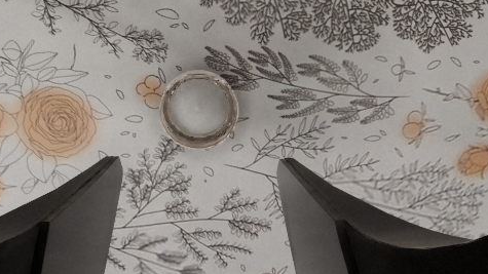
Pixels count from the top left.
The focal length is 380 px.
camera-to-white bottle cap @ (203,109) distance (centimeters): 20
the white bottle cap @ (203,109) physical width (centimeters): 4
